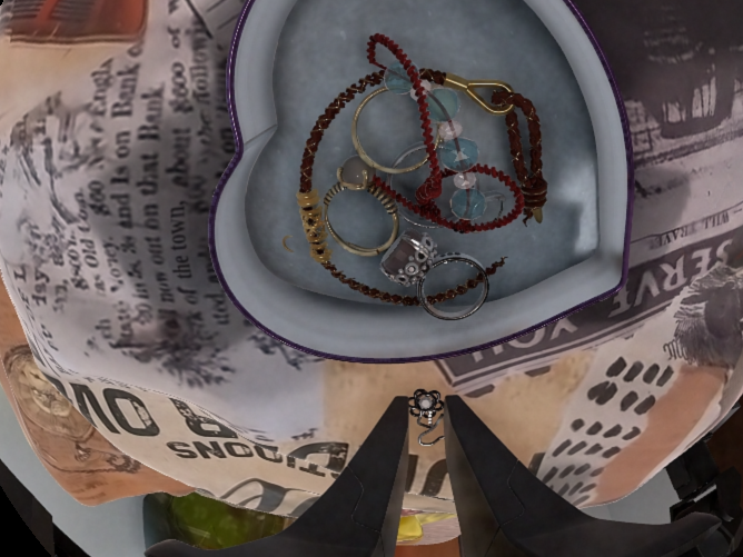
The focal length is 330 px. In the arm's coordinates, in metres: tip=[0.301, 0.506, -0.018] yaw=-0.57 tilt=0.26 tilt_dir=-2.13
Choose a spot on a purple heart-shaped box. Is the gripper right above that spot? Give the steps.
Purple heart-shaped box: pixel (324, 331)
Going straight down, the gripper lands at: (420, 328)
Gap right in the picture: about -0.030 m
Gap up in the picture: about 0.020 m
Picture right, in the arm's axes = (cos(yaw), sin(yaw)) = (cos(-0.57), sin(-0.57)) = (0.842, -0.540)
Picture up, in the arm's axes = (-sin(yaw), cos(yaw)) = (0.540, 0.842)
Move = gap right * picture right + gap up * picture up = -0.030 * (0.842, -0.540) + 0.020 * (0.540, 0.842) = (-0.014, 0.033) m
Goal = tip + move = (0.301, 0.506) + (-0.014, 0.033) = (0.287, 0.539) m
Distance to move = sqrt((-0.014)^2 + 0.033^2) = 0.036 m
Lined up (within 0.02 m)? 0.036 >= 0.02, so no
